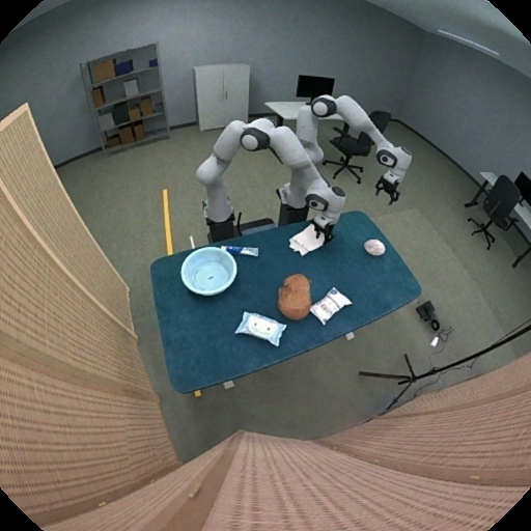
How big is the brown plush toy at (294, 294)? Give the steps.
Physical span ≈ 19.4 cm
Edges: (293, 319), (295, 274)
Span in the image = √((295 − 293)² + (319 − 274)²) = 45 px
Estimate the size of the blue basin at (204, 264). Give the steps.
Physical span ≈ 25.8 cm
Edges: (181, 271), (236, 271)
Span in the image = 236 − 181 = 55 px
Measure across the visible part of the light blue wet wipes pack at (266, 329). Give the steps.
Physical span ≈ 17.4 cm
Edges: (241, 322), (280, 334)
Span in the image = √((280 − 241)² + (334 − 322)²) = 41 px
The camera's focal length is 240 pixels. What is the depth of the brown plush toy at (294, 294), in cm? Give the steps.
Distance from the camera = focal length × physical span ÷ span in the image = 240 × 19.4 ÷ 45 = 103.5 cm
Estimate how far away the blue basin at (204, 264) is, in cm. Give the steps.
Distance from the camera = focal length × physical span ÷ span in the image = 240 × 25.8 ÷ 55 = 112.6 cm
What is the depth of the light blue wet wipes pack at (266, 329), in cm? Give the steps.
Distance from the camera = focal length × physical span ÷ span in the image = 240 × 17.4 ÷ 41 = 101.9 cm
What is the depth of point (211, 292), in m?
1.011
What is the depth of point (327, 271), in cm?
122.1
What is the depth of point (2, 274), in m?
0.393
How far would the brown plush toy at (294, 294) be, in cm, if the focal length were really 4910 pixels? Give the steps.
Distance from the camera = focal length × physical span ÷ span in the image = 4910 × 19.4 ÷ 45 = 2116.8 cm
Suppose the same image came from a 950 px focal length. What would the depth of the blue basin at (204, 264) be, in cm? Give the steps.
Distance from the camera = focal length × physical span ÷ span in the image = 950 × 25.8 ÷ 55 = 445.6 cm
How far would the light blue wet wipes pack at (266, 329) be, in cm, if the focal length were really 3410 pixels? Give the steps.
Distance from the camera = focal length × physical span ÷ span in the image = 3410 × 17.4 ÷ 41 = 1447.2 cm
